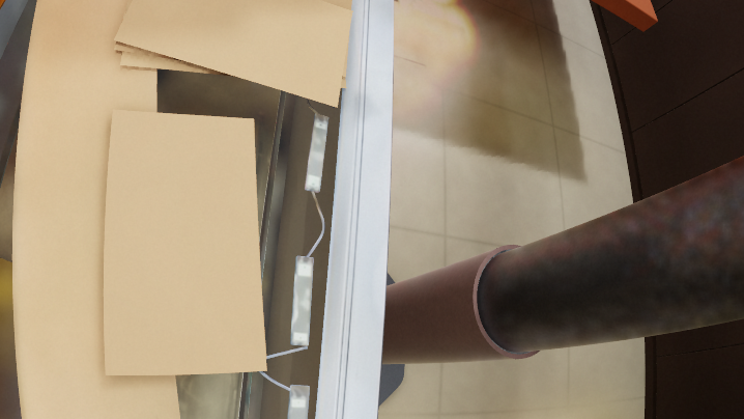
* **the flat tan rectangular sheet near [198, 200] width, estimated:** 4.2 inches
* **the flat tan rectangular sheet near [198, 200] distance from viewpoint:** 13.4 inches
